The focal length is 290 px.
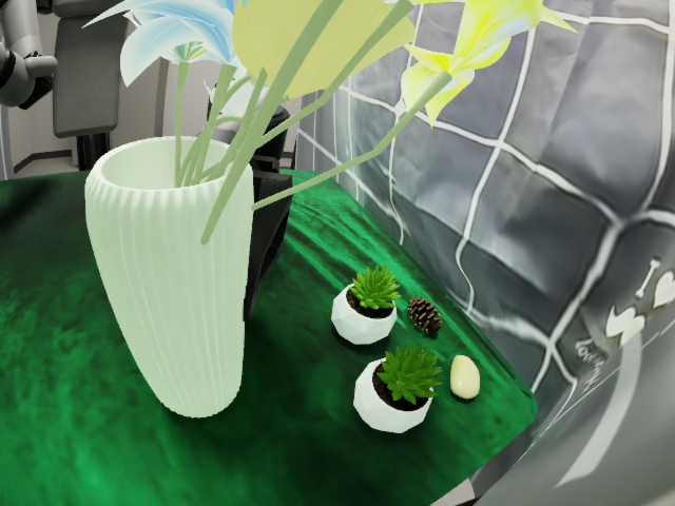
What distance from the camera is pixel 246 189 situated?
0.102m

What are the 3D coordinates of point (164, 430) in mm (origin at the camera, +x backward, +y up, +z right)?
(-157, -129, -126)

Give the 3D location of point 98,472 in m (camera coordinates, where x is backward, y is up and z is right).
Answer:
(-0.108, -0.150, -0.163)

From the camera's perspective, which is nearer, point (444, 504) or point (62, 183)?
point (62, 183)

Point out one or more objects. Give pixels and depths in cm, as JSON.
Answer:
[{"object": "yellow lily", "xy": [514, 18], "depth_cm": 8.0}, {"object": "blue lily", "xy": [143, 47], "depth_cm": 7.2}, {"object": "potted succulent", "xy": [355, 307], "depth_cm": 25.9}, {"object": "beige stone", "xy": [463, 365], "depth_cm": 26.1}]

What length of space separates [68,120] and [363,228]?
0.685m

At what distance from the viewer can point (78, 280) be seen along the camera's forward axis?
0.233m

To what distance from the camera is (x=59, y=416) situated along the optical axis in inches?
4.83

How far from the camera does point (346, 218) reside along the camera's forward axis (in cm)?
50.9

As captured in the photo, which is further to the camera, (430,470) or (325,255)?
(325,255)

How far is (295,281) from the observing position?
1.103ft

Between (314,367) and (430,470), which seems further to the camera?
(314,367)

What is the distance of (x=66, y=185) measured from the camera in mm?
377

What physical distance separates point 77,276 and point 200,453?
9.63 inches

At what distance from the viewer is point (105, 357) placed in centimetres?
18.3

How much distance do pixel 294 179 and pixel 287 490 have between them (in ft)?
1.856

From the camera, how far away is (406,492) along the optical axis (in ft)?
0.525

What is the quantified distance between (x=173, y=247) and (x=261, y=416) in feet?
0.546
